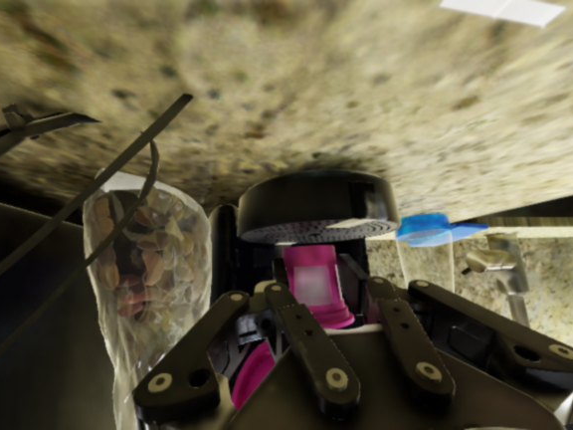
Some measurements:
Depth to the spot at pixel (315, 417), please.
Approx. 0.063 m

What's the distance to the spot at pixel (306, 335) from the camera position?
Approx. 0.082 m

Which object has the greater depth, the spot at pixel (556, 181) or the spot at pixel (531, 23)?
The spot at pixel (556, 181)

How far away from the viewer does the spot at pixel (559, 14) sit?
Approx. 0.066 m

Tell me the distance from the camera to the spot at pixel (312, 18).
Approx. 0.062 m

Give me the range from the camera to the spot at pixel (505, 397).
Approx. 0.069 m

